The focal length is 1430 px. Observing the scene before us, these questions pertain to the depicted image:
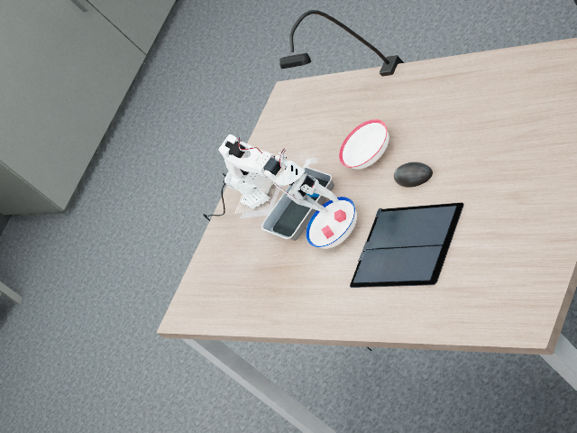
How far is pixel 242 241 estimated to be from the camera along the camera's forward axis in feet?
11.83

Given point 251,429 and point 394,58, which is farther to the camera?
point 251,429

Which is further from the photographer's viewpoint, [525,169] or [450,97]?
[450,97]

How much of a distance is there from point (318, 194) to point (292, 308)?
32.2 centimetres

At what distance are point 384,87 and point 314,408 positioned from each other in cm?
109.8

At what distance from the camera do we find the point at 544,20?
4574 millimetres

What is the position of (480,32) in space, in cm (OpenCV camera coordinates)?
(63.8, -61.1, 475.6)

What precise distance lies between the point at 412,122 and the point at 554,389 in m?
0.81

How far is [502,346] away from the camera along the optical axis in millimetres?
2829

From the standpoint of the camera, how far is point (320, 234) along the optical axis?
11.150 feet

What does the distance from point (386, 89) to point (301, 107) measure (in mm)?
292

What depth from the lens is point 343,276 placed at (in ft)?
10.73

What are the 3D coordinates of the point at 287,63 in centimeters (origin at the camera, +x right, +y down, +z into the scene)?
(-0.3, -36.6, 342.0)

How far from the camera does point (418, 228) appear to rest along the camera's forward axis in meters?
3.19

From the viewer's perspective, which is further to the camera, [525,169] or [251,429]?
[251,429]

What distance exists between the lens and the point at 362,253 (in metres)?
3.27

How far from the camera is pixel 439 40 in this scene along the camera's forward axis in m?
4.88
